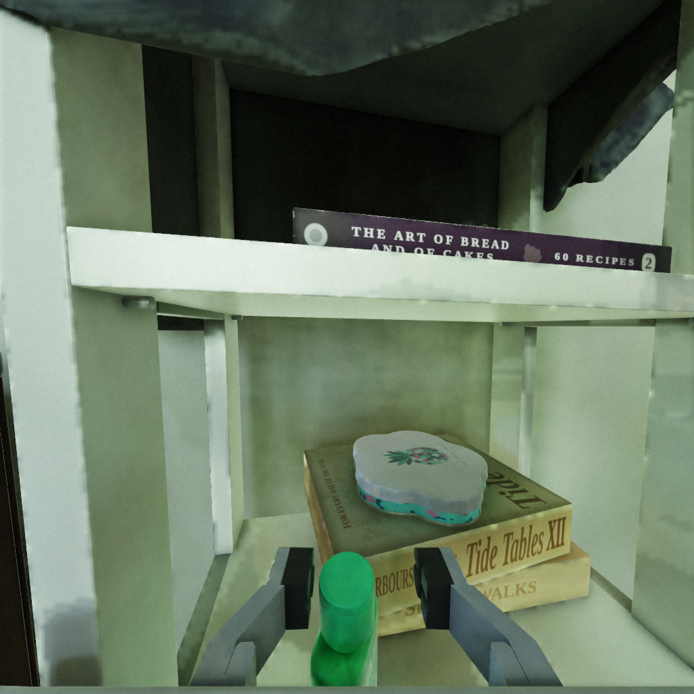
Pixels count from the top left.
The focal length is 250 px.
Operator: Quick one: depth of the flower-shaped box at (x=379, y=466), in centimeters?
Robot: 20.1 centimeters.
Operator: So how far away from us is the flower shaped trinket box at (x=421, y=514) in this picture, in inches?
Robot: 6.7 inches.
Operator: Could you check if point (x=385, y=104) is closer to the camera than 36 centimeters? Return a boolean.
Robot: True
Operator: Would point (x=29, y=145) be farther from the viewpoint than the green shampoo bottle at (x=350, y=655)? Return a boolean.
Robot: False
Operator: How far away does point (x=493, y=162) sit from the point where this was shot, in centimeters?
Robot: 29.4 centimeters.
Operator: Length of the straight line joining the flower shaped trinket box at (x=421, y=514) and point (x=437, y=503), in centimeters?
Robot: 1.6 centimeters.
